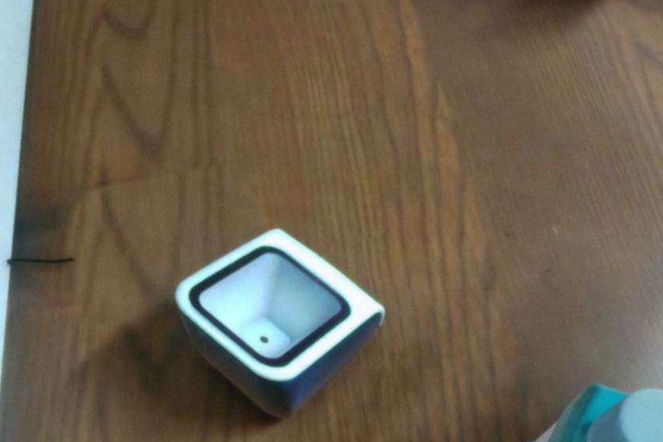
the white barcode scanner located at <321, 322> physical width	4.1 inches
